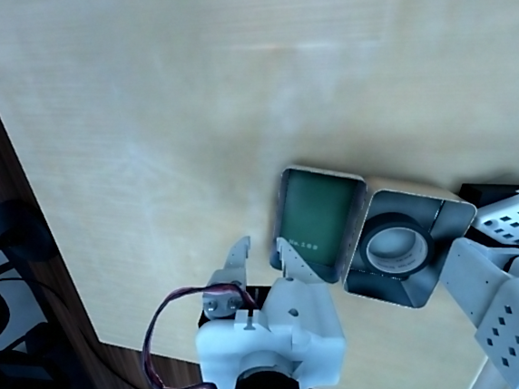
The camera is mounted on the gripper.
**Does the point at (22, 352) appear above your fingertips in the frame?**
no

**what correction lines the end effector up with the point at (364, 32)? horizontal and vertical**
right: 8.3 centimeters / up: 16.3 centimeters

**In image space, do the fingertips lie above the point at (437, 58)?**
no

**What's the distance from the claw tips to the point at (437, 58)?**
20.0 centimeters

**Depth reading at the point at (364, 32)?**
15.8 centimeters

